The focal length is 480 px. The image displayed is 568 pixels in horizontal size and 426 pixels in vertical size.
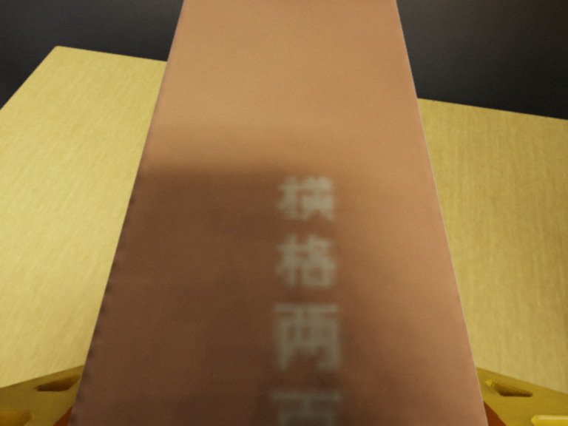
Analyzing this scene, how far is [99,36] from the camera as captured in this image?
42.6cm

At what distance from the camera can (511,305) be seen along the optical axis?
236 mm

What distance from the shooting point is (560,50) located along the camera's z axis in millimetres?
362

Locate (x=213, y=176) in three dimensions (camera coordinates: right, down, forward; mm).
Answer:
(-10, -5, 66)

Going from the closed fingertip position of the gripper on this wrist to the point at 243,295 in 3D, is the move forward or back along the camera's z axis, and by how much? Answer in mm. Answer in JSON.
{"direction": "back", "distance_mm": 39}

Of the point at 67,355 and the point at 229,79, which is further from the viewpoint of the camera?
the point at 67,355

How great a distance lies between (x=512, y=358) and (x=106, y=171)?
241mm

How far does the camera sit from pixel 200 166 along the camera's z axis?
0.067m

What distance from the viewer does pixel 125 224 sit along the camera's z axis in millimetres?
61

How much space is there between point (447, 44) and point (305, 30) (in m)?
0.322

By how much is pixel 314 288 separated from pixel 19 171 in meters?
0.287

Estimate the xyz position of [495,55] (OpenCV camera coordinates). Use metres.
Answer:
(0.163, -0.122, 0.371)

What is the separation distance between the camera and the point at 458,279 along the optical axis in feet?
0.803

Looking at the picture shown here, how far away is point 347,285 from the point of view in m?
0.056

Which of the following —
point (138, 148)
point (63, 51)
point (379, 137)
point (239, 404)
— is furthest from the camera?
point (63, 51)

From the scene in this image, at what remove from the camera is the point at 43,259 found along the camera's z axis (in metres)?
0.253

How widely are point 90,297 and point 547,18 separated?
351 mm

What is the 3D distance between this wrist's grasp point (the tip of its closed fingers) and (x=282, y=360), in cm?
4.7

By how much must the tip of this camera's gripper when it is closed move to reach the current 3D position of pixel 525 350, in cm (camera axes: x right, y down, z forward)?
(11.2, 3.0, 12.8)

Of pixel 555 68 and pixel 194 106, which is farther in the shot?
pixel 555 68

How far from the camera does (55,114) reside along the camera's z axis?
0.320 metres

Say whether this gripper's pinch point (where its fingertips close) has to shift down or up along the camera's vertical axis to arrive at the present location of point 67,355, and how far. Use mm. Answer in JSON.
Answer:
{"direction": "down", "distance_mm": 32}

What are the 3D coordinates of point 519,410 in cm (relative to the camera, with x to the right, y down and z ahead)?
(3.5, 2.9, 7.1)

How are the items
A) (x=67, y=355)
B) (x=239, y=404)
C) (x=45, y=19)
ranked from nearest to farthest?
(x=239, y=404)
(x=67, y=355)
(x=45, y=19)

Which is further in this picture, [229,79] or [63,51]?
[63,51]

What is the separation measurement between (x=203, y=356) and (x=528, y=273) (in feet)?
0.779
